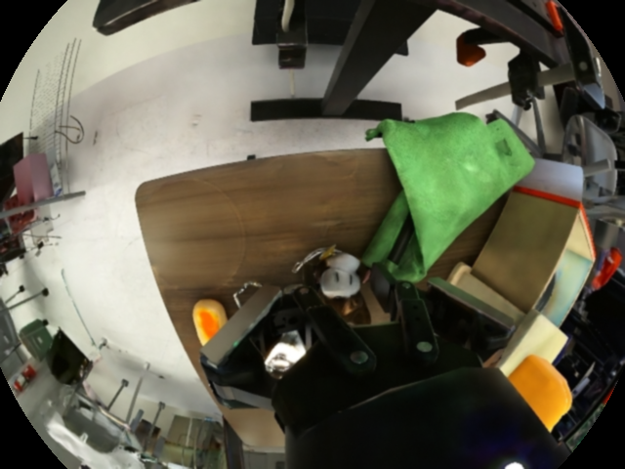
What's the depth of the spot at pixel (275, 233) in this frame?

188 millimeters.

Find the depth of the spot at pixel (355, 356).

70 millimeters.

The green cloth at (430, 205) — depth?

156 millimeters.

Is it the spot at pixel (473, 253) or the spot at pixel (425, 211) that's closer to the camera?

The spot at pixel (425, 211).

